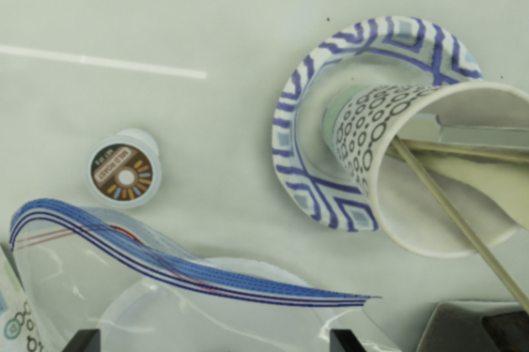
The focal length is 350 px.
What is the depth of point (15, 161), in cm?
27.1
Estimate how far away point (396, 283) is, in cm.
32.2
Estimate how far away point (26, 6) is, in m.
0.241
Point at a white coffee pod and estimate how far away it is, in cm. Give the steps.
Location: (109, 161)
Endpoints: (84, 183), (158, 158)
Span in pixels = sqrt((158 - 84)^2 + (183 - 158)^2) = 78 px
Actual span: about 5.1 cm
Distance = focal length * actual span / span in pixels = 350 * 5.1 / 78 = 22.9 cm
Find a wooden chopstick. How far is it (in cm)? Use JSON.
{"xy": [461, 222], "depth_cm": 18.0}
